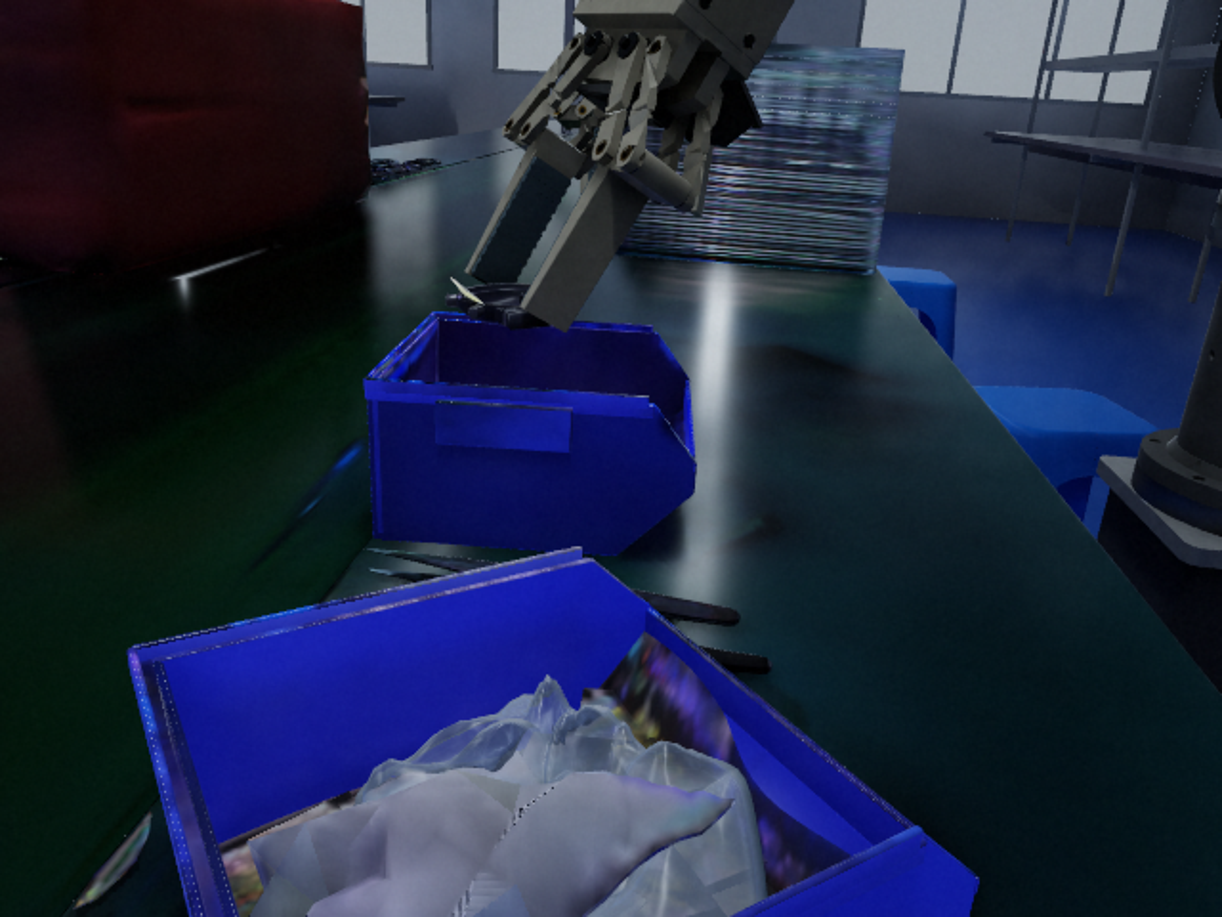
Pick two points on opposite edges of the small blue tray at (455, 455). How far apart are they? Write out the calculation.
Real size ≈ 13.2 cm
Edges: (368, 424), (694, 444)
Apparent size = √((694 - 368)² + (444 - 424)²) = 327 px
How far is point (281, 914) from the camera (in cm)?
16.4
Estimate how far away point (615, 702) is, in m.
0.234
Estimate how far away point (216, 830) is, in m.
0.199
